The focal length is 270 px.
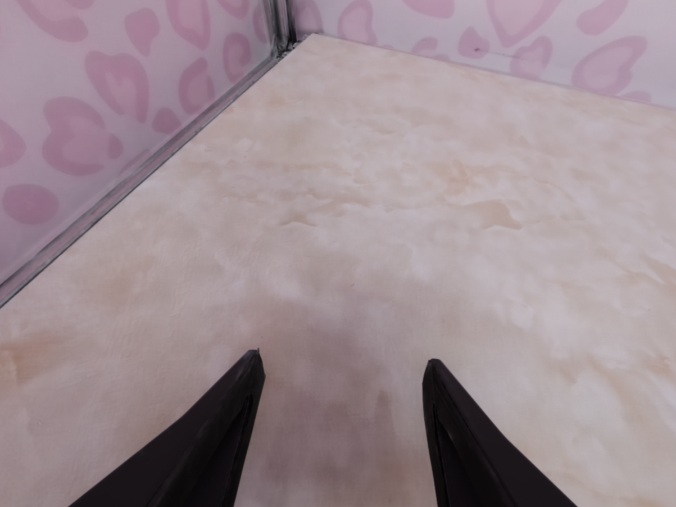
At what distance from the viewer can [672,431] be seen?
0.447ft

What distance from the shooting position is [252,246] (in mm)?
191

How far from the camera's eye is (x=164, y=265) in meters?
0.183

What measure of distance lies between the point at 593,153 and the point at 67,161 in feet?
1.530

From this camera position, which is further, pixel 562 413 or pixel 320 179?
pixel 320 179

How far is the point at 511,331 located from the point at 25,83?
37.6 cm

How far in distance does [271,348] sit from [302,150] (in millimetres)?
170

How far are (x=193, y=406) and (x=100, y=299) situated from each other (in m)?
0.147

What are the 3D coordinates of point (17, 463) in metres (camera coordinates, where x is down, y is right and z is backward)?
(0.097, -0.148, -0.127)

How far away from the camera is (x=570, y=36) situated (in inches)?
11.89

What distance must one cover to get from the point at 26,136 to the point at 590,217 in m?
0.437

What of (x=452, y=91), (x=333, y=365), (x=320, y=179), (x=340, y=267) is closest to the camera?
(x=333, y=365)

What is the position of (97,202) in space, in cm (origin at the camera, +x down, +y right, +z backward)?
(-4.9, -22.8, -26.3)

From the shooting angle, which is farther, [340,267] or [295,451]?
[340,267]

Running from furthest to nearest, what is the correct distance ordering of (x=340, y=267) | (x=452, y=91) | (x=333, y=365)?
(x=452, y=91) > (x=340, y=267) > (x=333, y=365)

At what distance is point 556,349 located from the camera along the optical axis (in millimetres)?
157

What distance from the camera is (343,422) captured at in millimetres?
137

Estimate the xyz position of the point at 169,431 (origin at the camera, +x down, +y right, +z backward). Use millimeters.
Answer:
(41, -39, -63)

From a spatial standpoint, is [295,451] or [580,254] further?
[580,254]

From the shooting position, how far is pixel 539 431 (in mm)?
136

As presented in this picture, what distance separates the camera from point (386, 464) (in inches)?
5.06

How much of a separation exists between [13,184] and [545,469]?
39.4 cm

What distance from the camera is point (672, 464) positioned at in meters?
0.129
